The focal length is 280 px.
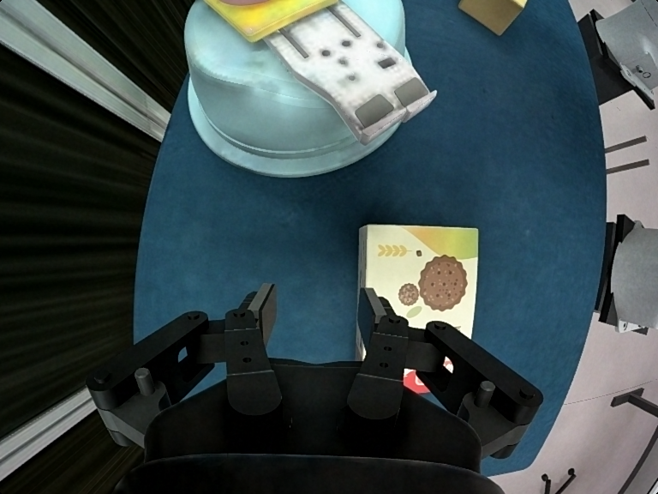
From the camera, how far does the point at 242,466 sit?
0.073ft

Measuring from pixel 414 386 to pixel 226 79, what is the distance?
0.290 metres

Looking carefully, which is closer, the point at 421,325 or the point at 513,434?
the point at 513,434

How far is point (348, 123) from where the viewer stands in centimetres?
15.6

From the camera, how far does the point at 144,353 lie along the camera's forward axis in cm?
7.3

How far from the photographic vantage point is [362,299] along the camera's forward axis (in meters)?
0.144

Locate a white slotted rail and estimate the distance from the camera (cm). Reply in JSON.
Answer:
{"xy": [332, 48], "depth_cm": 14.8}

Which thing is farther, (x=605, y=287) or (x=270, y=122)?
(x=605, y=287)

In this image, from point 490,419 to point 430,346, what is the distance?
0.042 meters

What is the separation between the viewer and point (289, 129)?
0.205 meters

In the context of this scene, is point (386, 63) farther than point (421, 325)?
No

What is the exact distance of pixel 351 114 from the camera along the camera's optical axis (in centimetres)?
14.9

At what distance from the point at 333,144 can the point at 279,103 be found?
7.9 centimetres

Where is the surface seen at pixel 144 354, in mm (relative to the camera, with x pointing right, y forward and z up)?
(-59, 73, -34)

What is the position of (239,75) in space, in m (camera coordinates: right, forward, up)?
(-0.062, 0.165, 0.120)

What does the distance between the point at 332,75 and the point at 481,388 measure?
171 millimetres

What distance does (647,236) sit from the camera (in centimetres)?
22.6

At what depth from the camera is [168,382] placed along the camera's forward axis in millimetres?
78
